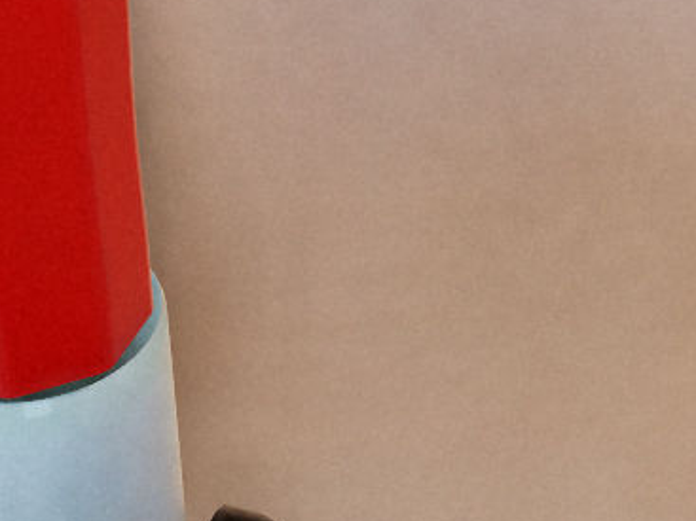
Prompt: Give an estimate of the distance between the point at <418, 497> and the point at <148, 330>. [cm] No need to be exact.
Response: Estimated: 5 centimetres.

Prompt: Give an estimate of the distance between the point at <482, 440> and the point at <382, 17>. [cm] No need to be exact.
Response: Estimated: 4 centimetres.

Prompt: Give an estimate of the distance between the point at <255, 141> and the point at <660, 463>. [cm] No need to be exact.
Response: Estimated: 5 centimetres.

